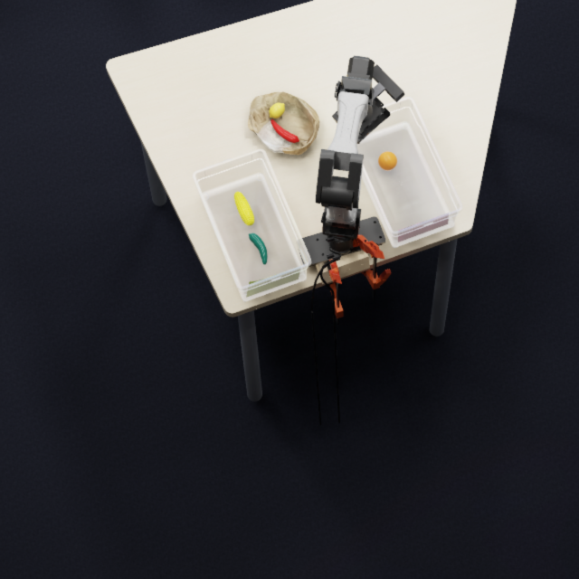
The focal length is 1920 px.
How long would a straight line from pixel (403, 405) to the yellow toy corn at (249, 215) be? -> Around 0.88 meters, point to point.
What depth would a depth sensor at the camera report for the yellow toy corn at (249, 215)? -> Estimated at 4.48 meters.
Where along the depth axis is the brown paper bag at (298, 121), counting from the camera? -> Approximately 4.61 meters.
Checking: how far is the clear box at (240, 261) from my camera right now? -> The clear box at (240, 261) sits about 4.47 meters away.
